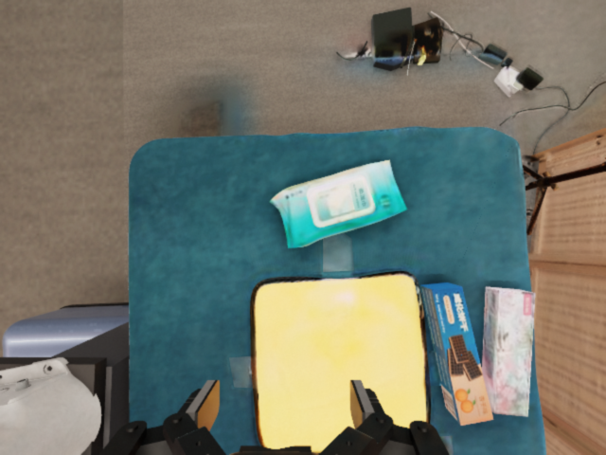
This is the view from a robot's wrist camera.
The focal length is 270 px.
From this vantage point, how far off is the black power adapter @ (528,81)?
119.5 centimetres
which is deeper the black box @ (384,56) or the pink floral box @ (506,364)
the black box
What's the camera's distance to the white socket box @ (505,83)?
123.4 centimetres
